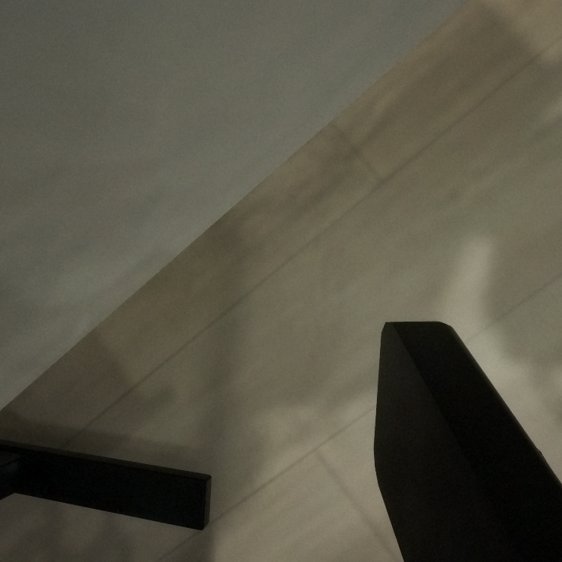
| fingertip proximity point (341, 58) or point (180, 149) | point (180, 149) |
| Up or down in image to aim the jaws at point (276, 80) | up |
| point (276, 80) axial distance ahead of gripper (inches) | 2 |
